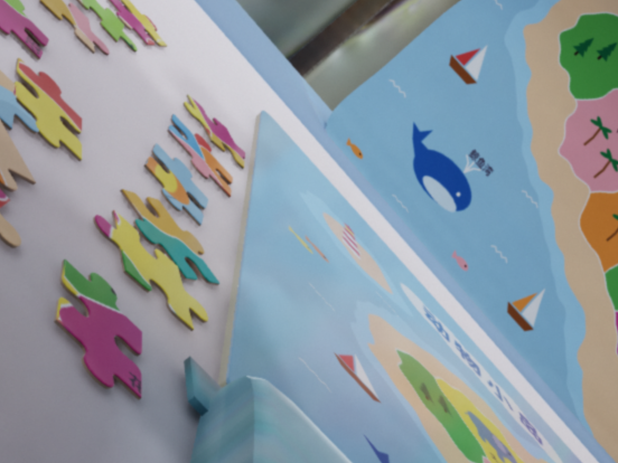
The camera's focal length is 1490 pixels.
1. Measure how much further back the surface at (530, 56) is relative to the surface at (115, 121). In metres, please. No need to be exact. Answer in a sentence.
The surface at (530, 56) is farther by 0.39 metres.
2. How far into the scene is the surface at (8, 234), counting from the camera? In metres, please. No need to be exact. Tell me briefly.
Maybe 0.27 metres.
3. Next: depth of the surface at (615, 129) minus depth of the surface at (392, 277). In metres, please. No need to be exact. Tell me briefly.
By about 0.23 metres.
4. Depth reading at the surface at (462, 276)? In metres, please. No need to be exact. Tell me briefly.
0.75 metres or so.
5. How far does the camera sit from the surface at (148, 150)? In metres, please. No need to be exact. Tell me briefly.
Depth: 0.41 metres.
